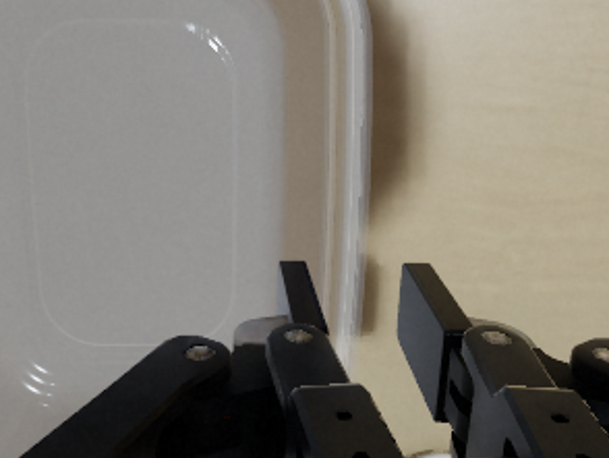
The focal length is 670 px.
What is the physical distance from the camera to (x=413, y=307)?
0.16m

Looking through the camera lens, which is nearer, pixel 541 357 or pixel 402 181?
pixel 541 357

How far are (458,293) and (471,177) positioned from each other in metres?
0.05

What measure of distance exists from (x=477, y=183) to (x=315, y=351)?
0.16 meters

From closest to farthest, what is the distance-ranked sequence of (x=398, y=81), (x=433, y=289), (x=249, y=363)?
(x=249, y=363), (x=433, y=289), (x=398, y=81)

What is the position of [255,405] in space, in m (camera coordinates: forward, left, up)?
(0.121, 0.009, -0.031)

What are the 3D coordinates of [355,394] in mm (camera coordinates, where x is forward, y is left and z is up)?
(103, -7, -24)

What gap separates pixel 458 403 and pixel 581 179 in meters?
0.16

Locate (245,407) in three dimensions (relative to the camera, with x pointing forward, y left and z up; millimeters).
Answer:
(120, 10, -31)

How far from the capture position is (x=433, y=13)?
24.1 centimetres

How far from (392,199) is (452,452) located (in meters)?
0.14

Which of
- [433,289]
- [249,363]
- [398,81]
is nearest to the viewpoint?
[249,363]

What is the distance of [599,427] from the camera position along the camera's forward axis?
100 millimetres

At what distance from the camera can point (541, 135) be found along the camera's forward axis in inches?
10.25

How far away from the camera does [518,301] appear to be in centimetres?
28.3

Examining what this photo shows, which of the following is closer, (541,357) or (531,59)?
(541,357)

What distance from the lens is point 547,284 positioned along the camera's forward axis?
282mm

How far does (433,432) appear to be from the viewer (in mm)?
301

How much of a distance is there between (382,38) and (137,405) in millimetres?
176

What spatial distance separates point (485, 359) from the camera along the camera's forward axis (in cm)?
12.3

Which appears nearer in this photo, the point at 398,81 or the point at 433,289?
the point at 433,289

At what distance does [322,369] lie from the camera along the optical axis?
116 millimetres

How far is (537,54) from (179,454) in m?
0.20
